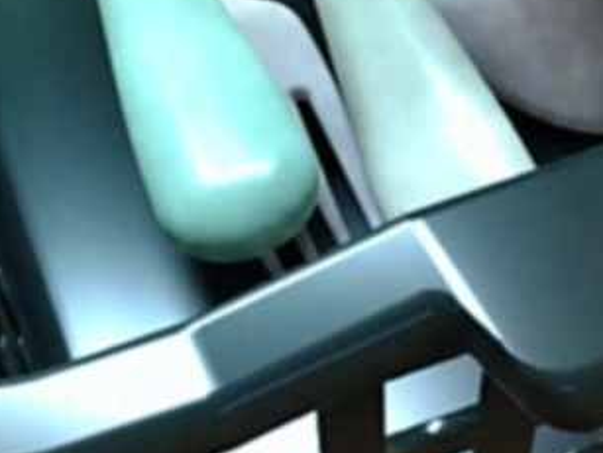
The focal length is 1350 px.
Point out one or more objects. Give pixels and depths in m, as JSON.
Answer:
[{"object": "off-white fork", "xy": [405, 67], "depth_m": 0.193}, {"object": "mint green fork", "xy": [217, 95], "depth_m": 0.181}]

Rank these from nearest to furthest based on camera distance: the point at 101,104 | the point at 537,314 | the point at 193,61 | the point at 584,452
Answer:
the point at 537,314 < the point at 584,452 < the point at 193,61 < the point at 101,104

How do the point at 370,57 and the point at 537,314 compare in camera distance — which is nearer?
the point at 537,314

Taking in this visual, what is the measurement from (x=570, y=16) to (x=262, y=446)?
0.265 feet

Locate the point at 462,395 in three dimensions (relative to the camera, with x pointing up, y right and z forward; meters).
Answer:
(-0.021, 0.020, 0.170)

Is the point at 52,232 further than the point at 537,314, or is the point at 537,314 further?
the point at 52,232

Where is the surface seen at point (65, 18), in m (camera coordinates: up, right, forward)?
(0.035, -0.040, 0.227)

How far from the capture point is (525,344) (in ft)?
0.220

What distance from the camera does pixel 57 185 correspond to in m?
0.201

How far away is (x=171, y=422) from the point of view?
2.75 inches

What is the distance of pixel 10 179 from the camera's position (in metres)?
0.202

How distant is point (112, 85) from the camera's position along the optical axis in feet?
0.705

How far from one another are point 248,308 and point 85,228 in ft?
0.410

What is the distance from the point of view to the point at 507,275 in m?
0.070

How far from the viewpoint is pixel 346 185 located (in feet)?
0.644

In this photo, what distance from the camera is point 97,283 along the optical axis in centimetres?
18.7

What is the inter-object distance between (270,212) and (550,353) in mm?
103
